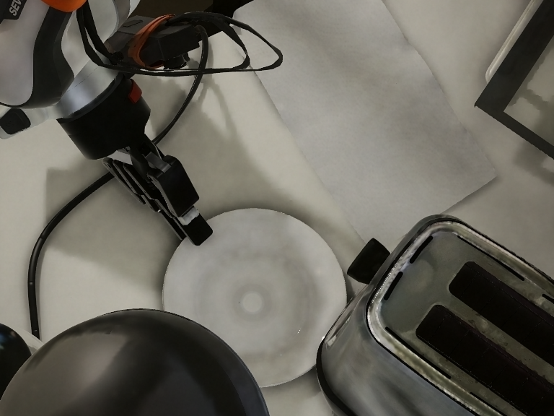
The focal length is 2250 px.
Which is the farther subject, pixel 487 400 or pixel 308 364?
pixel 308 364

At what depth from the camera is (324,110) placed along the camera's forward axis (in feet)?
7.091

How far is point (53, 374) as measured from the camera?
4.781 ft

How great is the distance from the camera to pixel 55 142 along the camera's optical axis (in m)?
2.141

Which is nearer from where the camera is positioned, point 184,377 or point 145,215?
point 184,377

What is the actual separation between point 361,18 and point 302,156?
15.4 cm

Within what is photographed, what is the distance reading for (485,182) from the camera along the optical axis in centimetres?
214.8

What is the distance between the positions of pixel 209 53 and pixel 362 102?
0.156 meters

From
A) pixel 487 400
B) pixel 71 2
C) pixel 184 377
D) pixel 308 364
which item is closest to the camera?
pixel 184 377

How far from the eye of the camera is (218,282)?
2104mm

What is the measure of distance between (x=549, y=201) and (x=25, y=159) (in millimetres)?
500

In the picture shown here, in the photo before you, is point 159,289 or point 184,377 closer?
point 184,377

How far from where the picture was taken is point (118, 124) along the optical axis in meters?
2.005

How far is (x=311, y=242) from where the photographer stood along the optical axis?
6.915 ft

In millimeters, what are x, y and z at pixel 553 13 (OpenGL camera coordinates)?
(265, 186, -2154)

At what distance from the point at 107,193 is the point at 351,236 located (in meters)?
0.235

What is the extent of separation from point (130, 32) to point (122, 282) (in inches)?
9.23

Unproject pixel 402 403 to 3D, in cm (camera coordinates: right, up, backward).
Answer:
(10.9, -16.9, -195.3)

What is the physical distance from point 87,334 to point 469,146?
0.768 m

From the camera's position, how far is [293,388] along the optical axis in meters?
2.080

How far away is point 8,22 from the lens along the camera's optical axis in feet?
5.935

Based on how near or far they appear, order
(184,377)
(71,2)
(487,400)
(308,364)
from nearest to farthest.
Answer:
1. (184,377)
2. (71,2)
3. (487,400)
4. (308,364)

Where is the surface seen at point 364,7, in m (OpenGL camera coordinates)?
(0.086, 0.196, -2.199)
